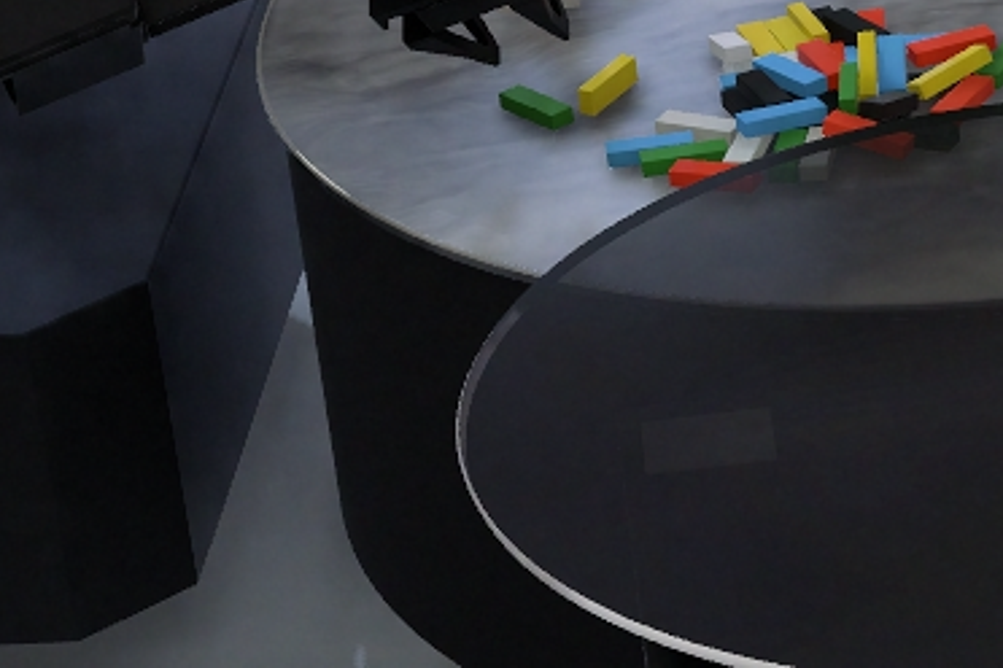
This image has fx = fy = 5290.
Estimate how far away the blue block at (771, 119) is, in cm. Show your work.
Actual size ≈ 5.5 cm
Edges: (736, 127), (827, 108)
Size in the image = √((827 - 736)² + (127 - 108)²) = 93 px
Distance = focal length × actual size / size in the image = 5290 × 5.5 / 93 = 312.8 cm
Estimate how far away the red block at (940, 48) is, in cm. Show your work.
Actual size ≈ 5.4 cm
Edges: (908, 56), (994, 35)
Size in the image = √((994 - 908)² + (56 - 35)²) = 89 px
Distance = focal length × actual size / size in the image = 5290 × 5.4 / 89 = 321.0 cm
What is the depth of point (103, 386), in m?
3.13
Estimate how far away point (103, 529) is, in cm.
315.7
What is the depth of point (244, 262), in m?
3.40
